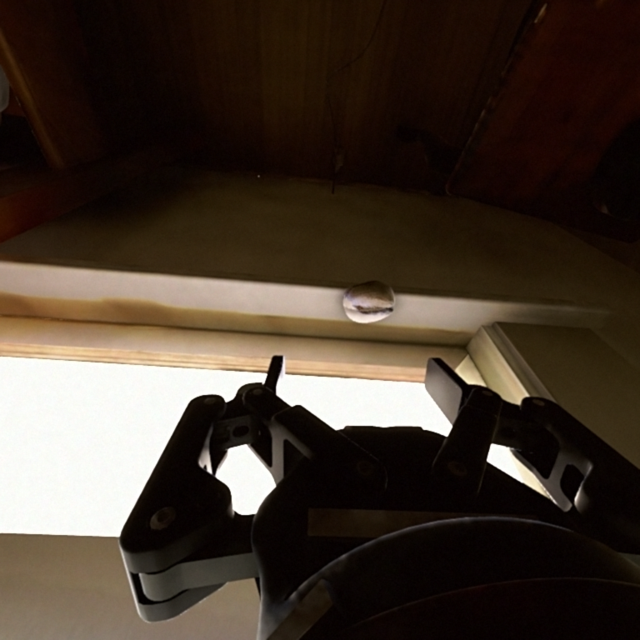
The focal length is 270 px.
If I wanted my jaws lined up with the spot at pixel (525, 176), how far would I slide sideways in centimeters?
right 30
The spot at pixel (622, 395): how far in front of the fingers, along the direction the hand points in centimeters?
8
Robot, how far are your fingertips from the spot at pixel (510, 322) in centimeters?
30
